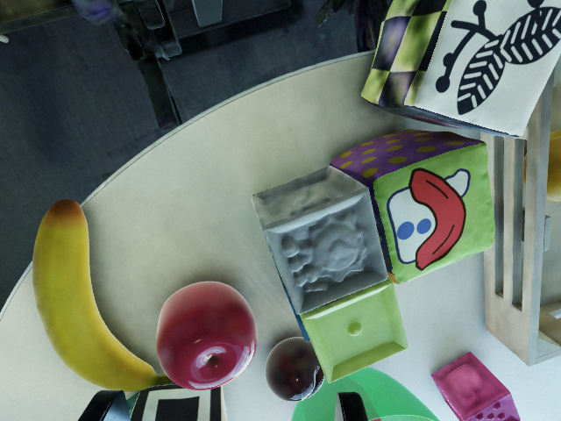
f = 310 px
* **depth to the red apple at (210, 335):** 20.6 cm
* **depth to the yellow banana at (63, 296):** 21.1 cm
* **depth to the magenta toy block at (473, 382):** 33.0 cm
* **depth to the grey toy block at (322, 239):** 15.1 cm
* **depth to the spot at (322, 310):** 16.3 cm
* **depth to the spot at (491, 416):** 31.9 cm
